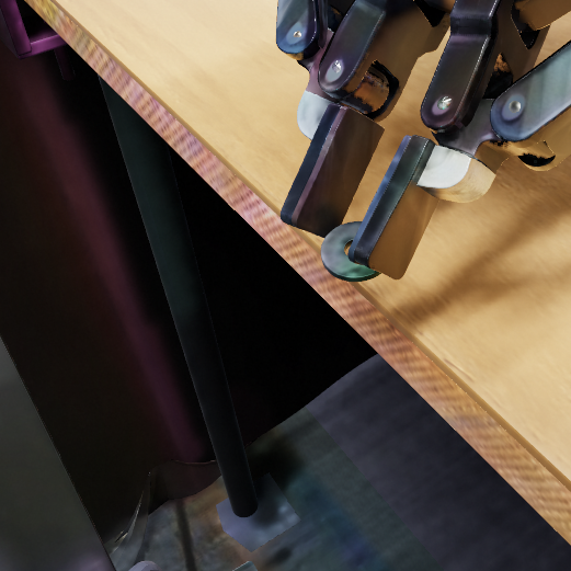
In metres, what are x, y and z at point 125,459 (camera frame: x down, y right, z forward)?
(0.239, -0.217, 1.045)

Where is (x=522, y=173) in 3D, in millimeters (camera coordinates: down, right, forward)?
(-44, 93, 285)

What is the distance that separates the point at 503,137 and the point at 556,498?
0.336 ft

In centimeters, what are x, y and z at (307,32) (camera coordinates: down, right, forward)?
(-7.2, 0.7, 21.2)

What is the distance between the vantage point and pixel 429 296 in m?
0.244

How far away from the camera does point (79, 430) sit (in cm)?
95.6

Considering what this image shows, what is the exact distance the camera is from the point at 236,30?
38.7 cm

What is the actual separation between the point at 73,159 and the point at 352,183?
58.5cm

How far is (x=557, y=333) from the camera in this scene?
0.228 metres

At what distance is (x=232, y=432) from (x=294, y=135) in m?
0.713

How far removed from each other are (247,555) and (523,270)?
94.0cm

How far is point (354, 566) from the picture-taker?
3.472 ft

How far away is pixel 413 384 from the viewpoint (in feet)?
0.820

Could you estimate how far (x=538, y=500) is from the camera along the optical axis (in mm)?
211

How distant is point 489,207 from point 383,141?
0.192ft

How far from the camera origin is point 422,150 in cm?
18.7

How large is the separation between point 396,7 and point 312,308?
3.029 feet

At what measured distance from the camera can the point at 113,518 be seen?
109.8 cm
